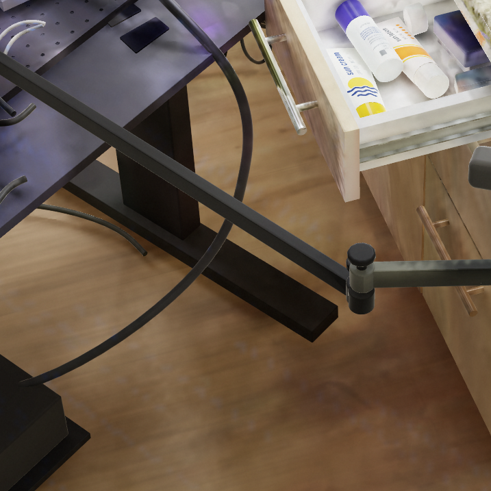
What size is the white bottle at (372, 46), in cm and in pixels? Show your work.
True size ~ 9.0 cm
Endpoints: (353, 19), (395, 78)
Size in pixels = sqrt((395 - 353)**2 + (78 - 19)**2) = 72 px
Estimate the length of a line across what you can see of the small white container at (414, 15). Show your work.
True size ~ 3.7 cm
Endpoints: (411, 4), (420, 33)
Size in pixels = sqrt((420 - 411)**2 + (33 - 4)**2) = 30 px
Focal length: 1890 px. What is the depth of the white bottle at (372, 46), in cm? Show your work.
Depth = focal length * true size / size in pixels = 1890 * 9.0 / 72 = 236.2 cm
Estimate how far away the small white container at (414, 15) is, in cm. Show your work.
Depth = focal length * true size / size in pixels = 1890 * 3.7 / 30 = 233.1 cm
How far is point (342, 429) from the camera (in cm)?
274.5
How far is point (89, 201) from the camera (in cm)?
303.0
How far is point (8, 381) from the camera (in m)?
2.646
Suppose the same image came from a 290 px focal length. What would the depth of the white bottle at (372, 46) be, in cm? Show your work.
Depth = focal length * true size / size in pixels = 290 * 9.0 / 72 = 36.2 cm
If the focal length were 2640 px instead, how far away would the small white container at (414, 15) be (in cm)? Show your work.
Depth = focal length * true size / size in pixels = 2640 * 3.7 / 30 = 325.6 cm
